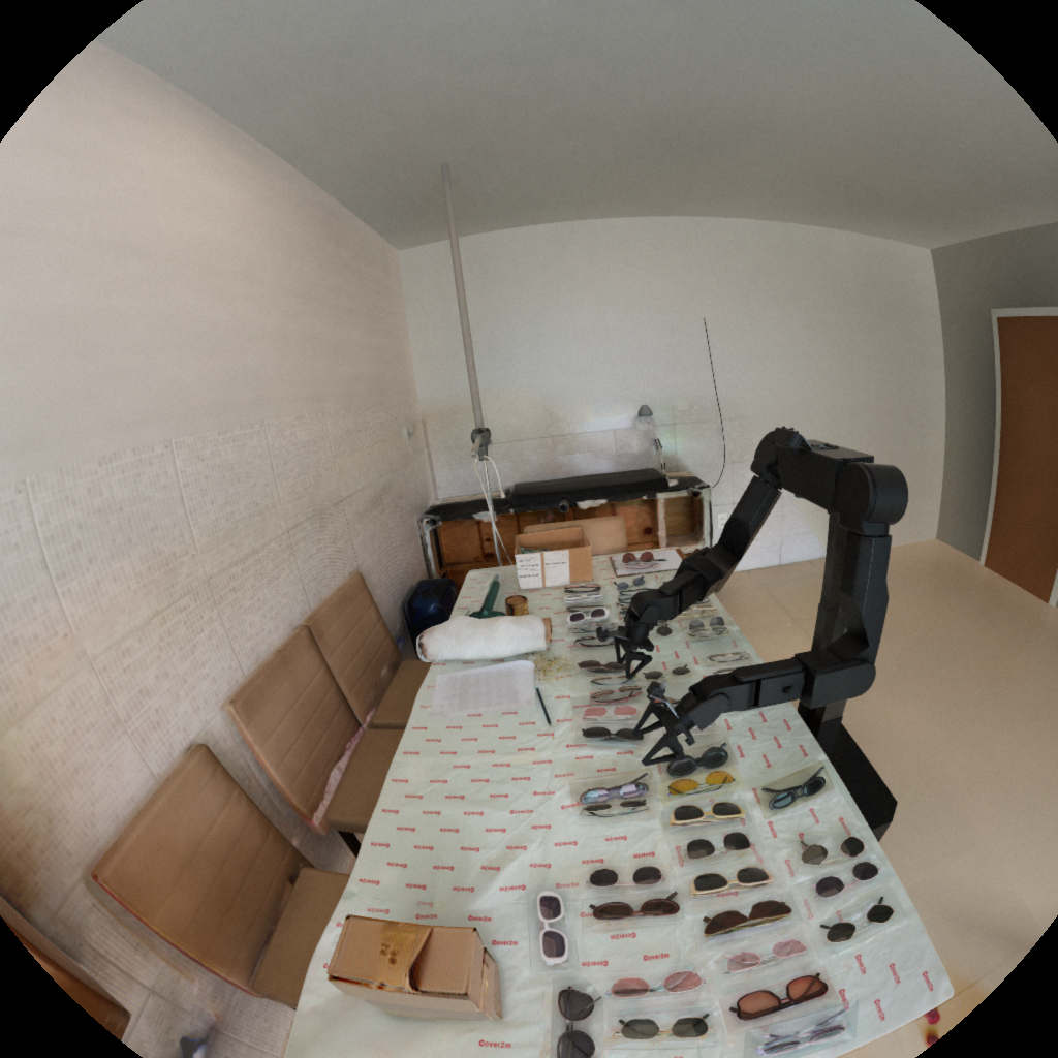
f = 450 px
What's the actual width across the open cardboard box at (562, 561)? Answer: 302 mm or so.
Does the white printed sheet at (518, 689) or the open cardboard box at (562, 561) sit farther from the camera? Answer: My answer is the open cardboard box.
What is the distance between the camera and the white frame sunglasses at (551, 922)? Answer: Estimated at 520 mm.
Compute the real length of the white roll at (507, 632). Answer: That's around 440 mm.
